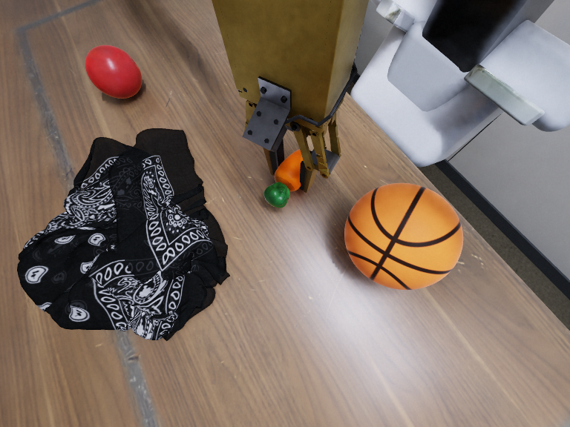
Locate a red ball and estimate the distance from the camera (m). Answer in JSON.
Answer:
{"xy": [114, 64], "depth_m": 0.368}

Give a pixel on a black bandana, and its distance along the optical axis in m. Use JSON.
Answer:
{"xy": [159, 277], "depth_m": 0.258}

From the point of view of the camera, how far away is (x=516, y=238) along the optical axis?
1129 millimetres

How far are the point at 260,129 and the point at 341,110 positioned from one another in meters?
0.266

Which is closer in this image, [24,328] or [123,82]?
[24,328]

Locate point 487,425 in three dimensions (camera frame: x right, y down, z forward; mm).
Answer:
(215, 225, 250)

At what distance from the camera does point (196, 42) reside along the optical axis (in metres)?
0.474

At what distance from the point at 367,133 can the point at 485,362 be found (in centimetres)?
33.5

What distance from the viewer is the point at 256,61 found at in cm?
16.0

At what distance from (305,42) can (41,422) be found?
0.463 m

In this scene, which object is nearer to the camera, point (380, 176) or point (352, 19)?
point (352, 19)

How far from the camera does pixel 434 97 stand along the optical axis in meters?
0.532

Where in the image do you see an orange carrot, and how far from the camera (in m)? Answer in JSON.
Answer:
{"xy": [279, 190], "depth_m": 0.299}

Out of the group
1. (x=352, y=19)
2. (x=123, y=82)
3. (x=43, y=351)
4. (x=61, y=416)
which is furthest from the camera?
(x=123, y=82)

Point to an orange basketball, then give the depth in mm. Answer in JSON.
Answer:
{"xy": [425, 229], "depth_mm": 206}

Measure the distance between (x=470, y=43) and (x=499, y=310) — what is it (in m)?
0.469

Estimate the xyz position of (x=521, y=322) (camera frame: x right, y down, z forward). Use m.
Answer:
(0.281, 0.130, 0.280)

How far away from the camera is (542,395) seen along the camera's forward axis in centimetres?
25.6

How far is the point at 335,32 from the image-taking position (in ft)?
0.382

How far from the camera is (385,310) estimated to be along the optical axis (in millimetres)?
292

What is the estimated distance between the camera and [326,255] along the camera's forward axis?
31.8cm
